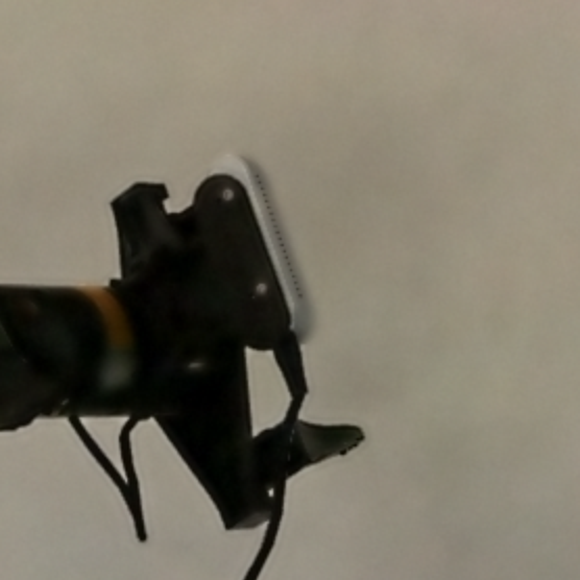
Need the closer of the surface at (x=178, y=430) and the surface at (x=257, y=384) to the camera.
the surface at (x=178, y=430)

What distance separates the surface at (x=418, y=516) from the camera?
1.48 m

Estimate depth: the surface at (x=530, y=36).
1.55 m

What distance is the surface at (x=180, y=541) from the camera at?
1.48 m

